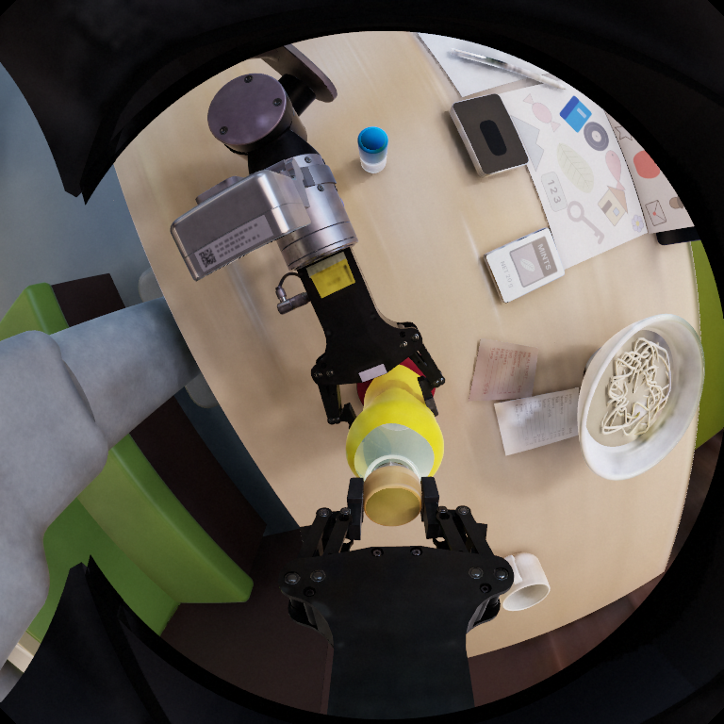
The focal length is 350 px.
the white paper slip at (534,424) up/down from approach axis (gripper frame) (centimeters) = 9 down
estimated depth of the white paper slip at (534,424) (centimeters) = 41
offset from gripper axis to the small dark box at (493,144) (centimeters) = 11 right, then 24 up
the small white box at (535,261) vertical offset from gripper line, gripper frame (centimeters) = 12 up
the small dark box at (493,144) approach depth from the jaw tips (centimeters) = 21
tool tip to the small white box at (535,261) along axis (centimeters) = 22
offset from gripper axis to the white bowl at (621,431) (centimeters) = 30 right, then 7 down
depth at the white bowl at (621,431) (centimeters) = 34
